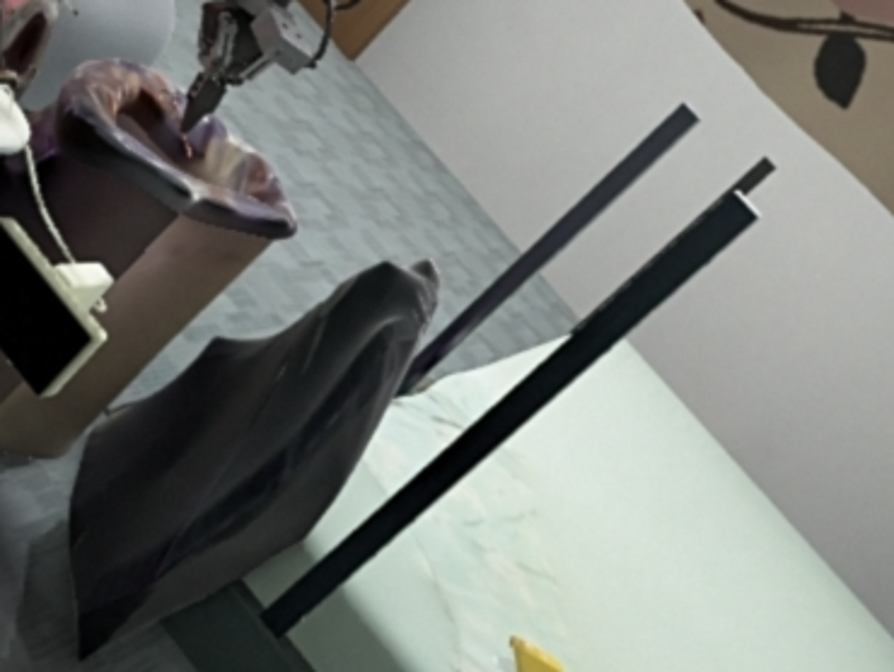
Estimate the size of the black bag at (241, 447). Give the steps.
True size ≈ 39.7 cm
Endpoints: (70, 555), (425, 333)
Size in pixels = sqrt((425 - 70)^2 + (555 - 333)^2) = 419 px
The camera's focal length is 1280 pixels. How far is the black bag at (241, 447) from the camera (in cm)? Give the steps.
Distance from the camera = focal length * true size / size in pixels = 1280 * 39.7 / 419 = 121.3 cm
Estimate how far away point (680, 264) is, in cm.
105.2
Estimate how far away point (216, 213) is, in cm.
111.8
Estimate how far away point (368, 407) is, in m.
1.083
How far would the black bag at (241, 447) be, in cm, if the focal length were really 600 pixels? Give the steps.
Distance from the camera = focal length * true size / size in pixels = 600 * 39.7 / 419 = 56.8 cm
